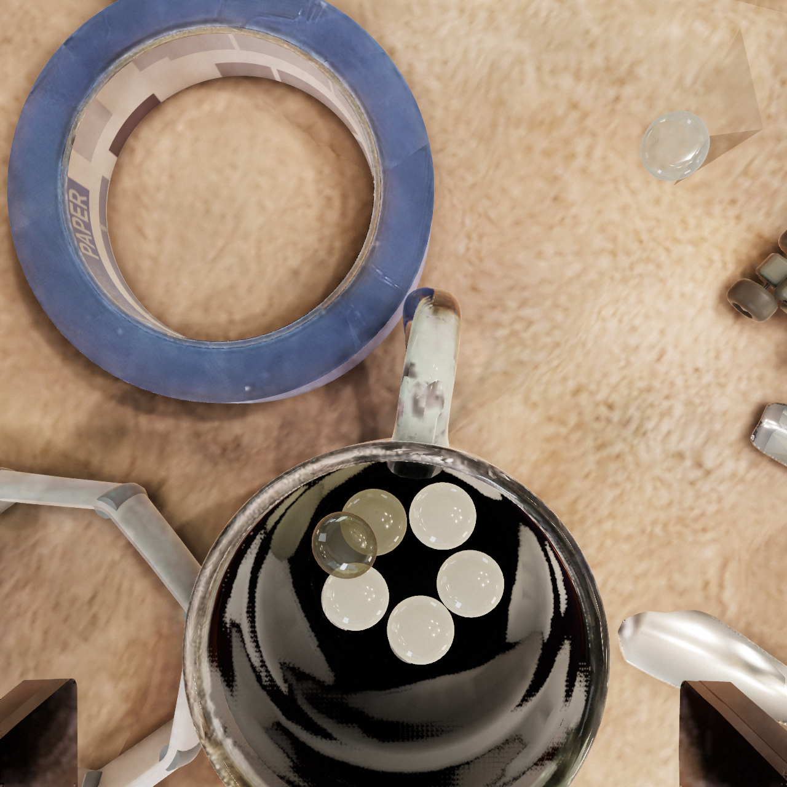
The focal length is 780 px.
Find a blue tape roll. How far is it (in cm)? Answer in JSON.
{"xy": [92, 291], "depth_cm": 19.5}
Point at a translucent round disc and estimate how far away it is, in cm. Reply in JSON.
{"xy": [353, 545], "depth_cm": 19.9}
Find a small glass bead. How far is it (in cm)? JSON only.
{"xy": [680, 132], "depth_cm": 21.1}
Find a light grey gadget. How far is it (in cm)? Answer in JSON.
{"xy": [157, 535], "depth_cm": 19.6}
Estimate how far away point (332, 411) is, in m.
0.220
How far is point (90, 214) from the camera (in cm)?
20.9
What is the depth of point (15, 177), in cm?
19.6
